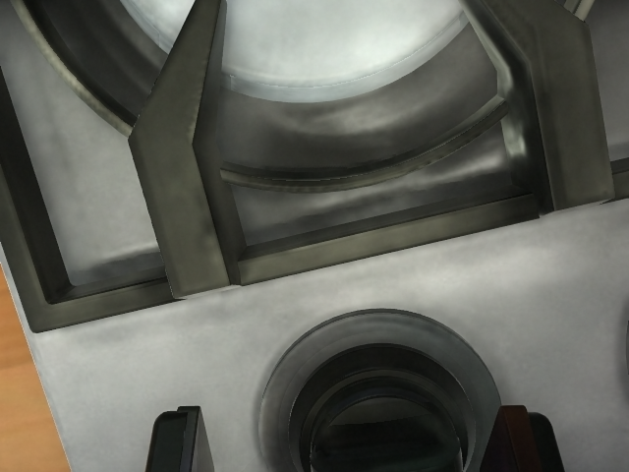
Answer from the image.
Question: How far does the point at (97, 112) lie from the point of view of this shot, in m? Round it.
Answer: The depth is 0.12 meters.

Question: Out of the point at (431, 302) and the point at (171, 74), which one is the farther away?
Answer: Probably the point at (431, 302).

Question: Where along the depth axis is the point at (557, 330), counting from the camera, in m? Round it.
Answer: Approximately 0.13 meters.

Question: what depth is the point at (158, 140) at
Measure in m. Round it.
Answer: I'd estimate 0.10 meters.

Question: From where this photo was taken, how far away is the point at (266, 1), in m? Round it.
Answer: Maybe 0.11 meters.

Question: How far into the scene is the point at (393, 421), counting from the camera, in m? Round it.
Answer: 0.12 meters.

